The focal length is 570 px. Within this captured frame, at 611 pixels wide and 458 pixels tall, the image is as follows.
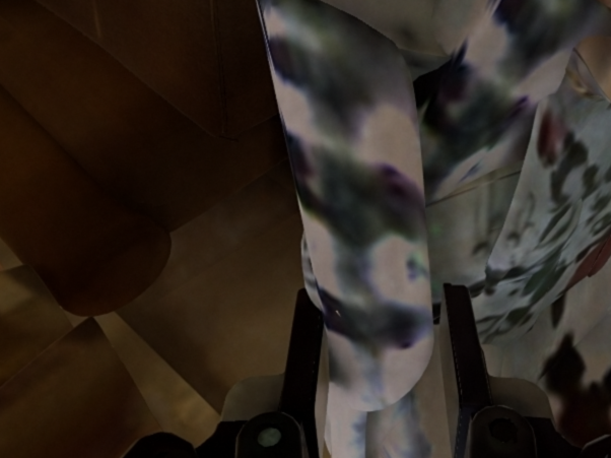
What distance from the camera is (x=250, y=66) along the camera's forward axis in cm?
75.4

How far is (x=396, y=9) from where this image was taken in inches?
4.39

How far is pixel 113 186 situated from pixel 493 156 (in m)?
0.820

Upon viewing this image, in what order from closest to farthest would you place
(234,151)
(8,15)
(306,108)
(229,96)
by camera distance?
(306,108) → (229,96) → (234,151) → (8,15)

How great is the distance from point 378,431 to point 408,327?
0.179 ft

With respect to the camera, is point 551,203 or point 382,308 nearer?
point 382,308

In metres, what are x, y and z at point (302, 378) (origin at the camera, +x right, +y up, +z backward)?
(0.000, -0.031, -0.120)

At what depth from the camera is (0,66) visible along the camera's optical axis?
101.6cm

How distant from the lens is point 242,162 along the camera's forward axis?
974 mm

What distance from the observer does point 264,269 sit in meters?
1.182

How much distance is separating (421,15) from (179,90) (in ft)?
2.481

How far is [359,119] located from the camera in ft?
0.318

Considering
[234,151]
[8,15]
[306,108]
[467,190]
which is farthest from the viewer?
[8,15]

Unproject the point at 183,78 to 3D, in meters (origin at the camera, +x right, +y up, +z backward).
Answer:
(-0.163, 0.205, -0.798)

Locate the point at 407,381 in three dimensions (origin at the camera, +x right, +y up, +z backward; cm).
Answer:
(2.4, -3.5, -13.1)

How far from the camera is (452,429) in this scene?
123mm

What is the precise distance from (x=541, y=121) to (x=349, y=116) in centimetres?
5.7

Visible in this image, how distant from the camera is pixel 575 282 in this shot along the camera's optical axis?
0.751 feet

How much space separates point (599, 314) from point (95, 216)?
2.498 feet

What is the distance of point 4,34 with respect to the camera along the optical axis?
1.033 metres

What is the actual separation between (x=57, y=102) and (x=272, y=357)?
1.794 ft

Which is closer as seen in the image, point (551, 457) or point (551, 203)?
point (551, 457)
